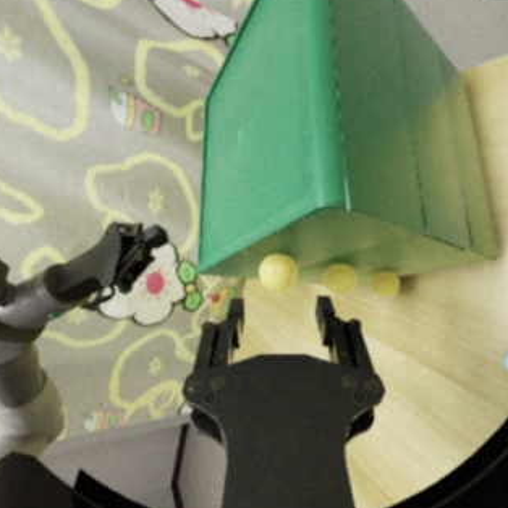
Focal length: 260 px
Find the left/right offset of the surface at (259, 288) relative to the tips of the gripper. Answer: 3.9 cm to the left.
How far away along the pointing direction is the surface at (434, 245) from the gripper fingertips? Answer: Approx. 2.7 cm.
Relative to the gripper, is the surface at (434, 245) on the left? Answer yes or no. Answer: No.
